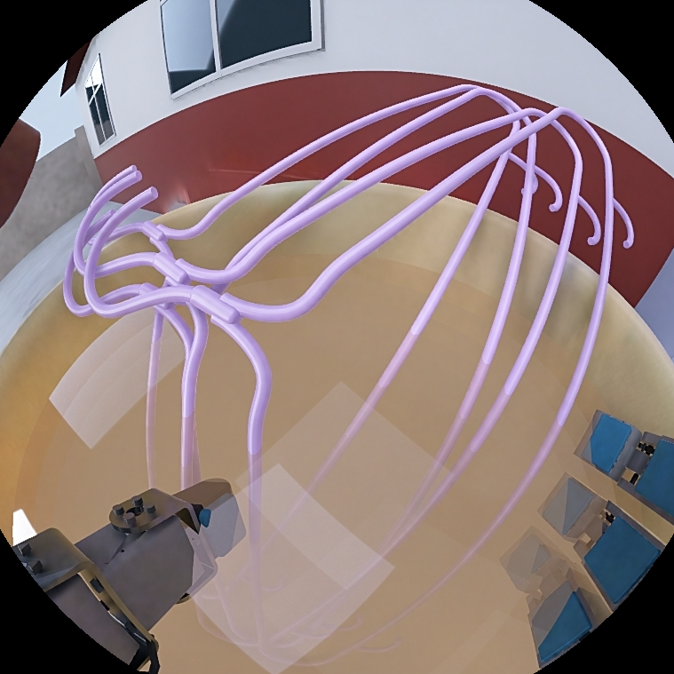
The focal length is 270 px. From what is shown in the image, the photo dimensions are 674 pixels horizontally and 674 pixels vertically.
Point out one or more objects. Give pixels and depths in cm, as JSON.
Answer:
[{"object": "light purple hanger", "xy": [215, 305], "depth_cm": 8.2}]

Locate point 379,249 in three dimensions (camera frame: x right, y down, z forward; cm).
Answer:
(2.5, -5.1, 14.9)

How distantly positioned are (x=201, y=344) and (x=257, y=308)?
0.096 ft

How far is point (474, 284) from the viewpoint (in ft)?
0.45

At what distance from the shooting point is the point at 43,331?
89mm

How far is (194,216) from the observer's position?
0.433 feet

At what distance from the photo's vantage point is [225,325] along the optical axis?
0.272 feet

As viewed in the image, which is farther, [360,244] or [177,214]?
[177,214]

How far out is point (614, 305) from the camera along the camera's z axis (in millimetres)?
81

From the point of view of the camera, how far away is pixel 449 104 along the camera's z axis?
104 millimetres

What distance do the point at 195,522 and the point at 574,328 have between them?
0.612 feet

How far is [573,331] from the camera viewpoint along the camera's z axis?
4.02 inches

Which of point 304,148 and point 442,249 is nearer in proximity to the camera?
point 304,148

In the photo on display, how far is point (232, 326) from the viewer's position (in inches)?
3.26

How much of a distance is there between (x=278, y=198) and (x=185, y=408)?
0.400 ft

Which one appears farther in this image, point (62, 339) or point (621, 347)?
point (62, 339)

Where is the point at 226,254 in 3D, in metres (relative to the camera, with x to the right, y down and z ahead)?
(-0.067, -0.050, 0.148)
